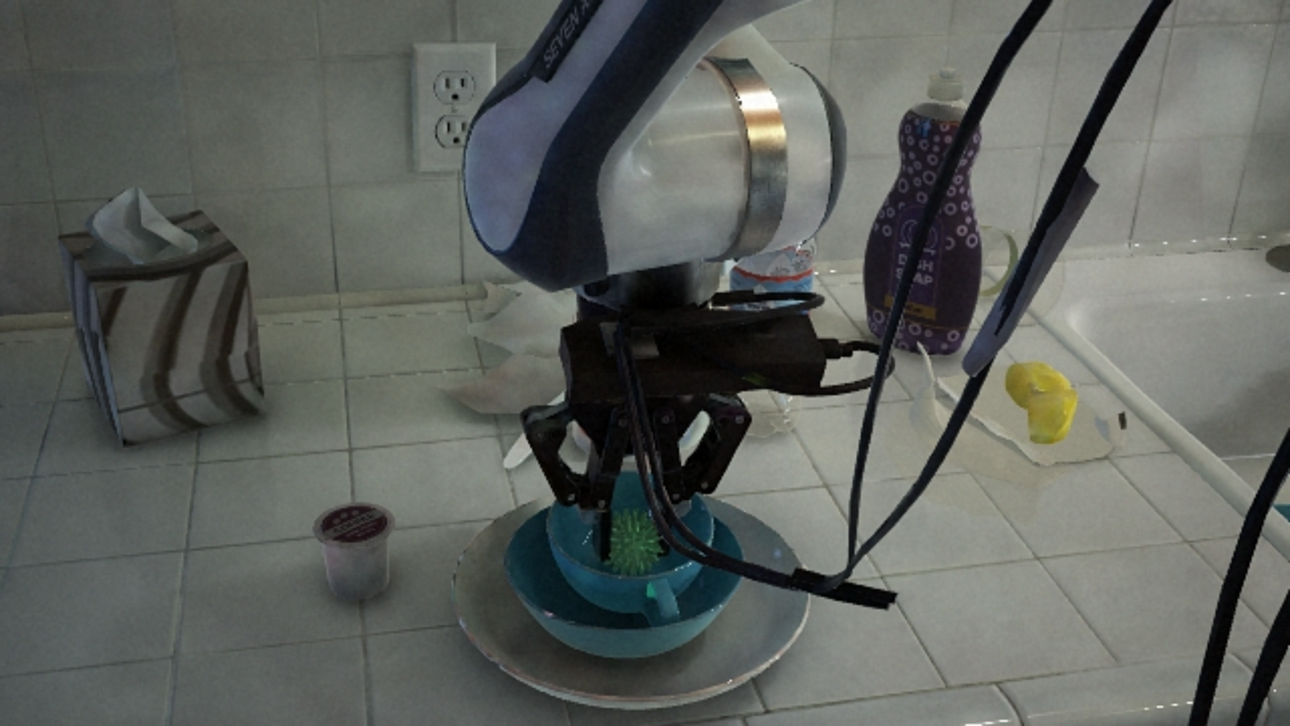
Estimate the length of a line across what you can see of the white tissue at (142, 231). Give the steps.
True span ≈ 4.1 cm
Opposite edges: (123, 253), (160, 213)
Apparent span = √((160 - 123)² + (253 - 213)²) = 54 px
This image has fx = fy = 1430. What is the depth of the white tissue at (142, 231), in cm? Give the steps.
Depth = focal length · true span / apparent span = 1430 · 4.1 / 54 = 108.6 cm
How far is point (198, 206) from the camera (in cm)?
121.6
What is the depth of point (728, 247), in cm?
67.3
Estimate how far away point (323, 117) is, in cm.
120.5
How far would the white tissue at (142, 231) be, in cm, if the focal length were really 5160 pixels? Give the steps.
Depth = focal length · true span / apparent span = 5160 · 4.1 / 54 = 391.8 cm
